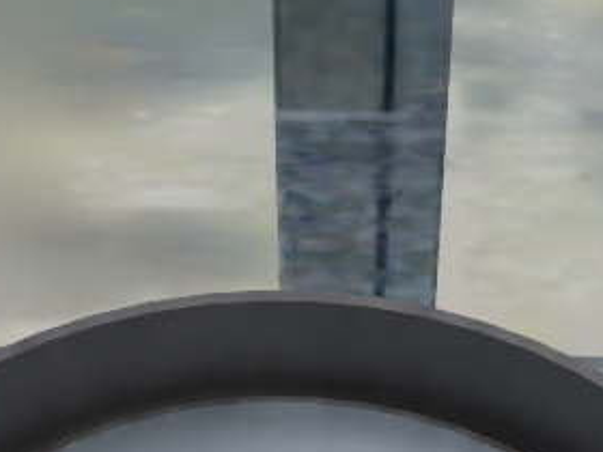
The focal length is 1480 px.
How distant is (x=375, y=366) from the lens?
91mm

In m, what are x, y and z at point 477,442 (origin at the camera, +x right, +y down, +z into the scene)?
(0.010, 0.013, 0.087)

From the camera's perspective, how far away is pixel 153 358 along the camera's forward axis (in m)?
0.090

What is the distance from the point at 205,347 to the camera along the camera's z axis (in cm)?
9.0

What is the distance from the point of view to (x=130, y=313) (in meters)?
0.088

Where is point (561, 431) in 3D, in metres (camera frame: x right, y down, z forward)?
(0.015, 0.012, 0.086)

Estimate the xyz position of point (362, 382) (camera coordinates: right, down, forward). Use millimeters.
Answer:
(4, 10, 91)

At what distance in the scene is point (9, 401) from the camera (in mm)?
86

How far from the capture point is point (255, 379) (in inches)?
3.61

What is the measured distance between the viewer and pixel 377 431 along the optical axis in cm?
8.8

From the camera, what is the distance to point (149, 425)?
8.8 centimetres

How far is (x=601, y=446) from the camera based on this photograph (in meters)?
0.084
